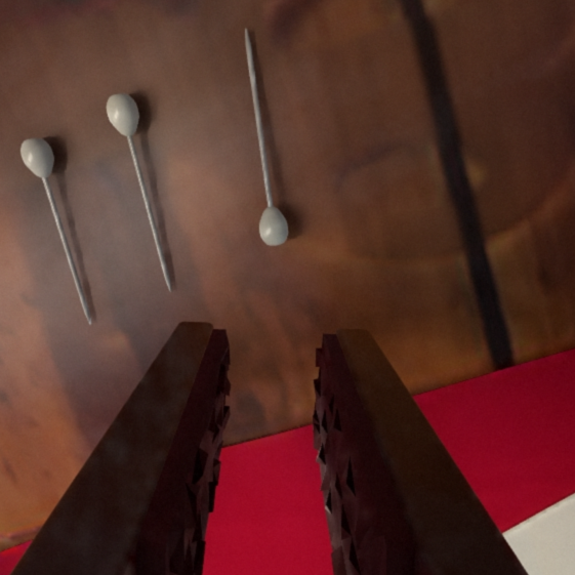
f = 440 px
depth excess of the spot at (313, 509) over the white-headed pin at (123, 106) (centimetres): 2.7
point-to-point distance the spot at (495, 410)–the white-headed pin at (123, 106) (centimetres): 9.9
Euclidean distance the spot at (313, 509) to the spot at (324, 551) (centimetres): 1.3
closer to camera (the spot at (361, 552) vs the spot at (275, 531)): spot at (361, 552)
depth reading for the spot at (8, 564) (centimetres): 12.0
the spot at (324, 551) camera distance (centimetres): 11.1
